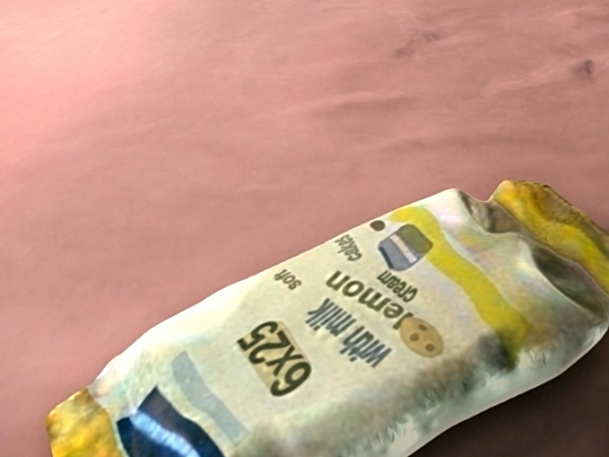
Q1. How far does the spot at x=32, y=261 lie from the point of view of this shot, in centimetres? Just the number.
A1. 43.3

Q2. What's the distance from my viewpoint to the spot at x=322, y=347, in centimetres? Just the number.
A2. 31.5

Q3. So how far away from us is the spot at x=213, y=409 in this picture, in centimetres? Just the number.
A3. 30.1

Q4. Which is closer to the camera if you compare the spot at x=15, y=31 and the spot at x=208, y=134?
A4. spot at x=208, y=134

Q5. Distance of the spot at x=30, y=167 from the lens, in centimetres? Just the number.
A5. 50.1

